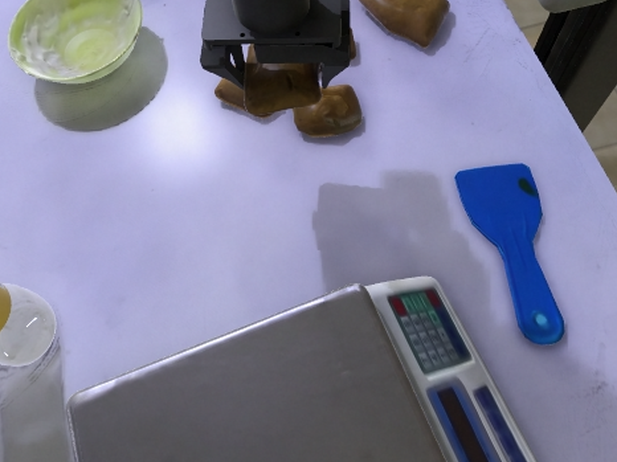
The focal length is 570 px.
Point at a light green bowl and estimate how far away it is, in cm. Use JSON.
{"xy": [69, 43], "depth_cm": 71.6}
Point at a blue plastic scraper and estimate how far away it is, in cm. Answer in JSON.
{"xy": [507, 209], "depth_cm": 55.6}
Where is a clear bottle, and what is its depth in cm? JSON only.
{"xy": [3, 314], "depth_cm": 47.0}
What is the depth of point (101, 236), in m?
0.59
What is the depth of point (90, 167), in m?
0.64
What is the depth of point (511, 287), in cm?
51.8
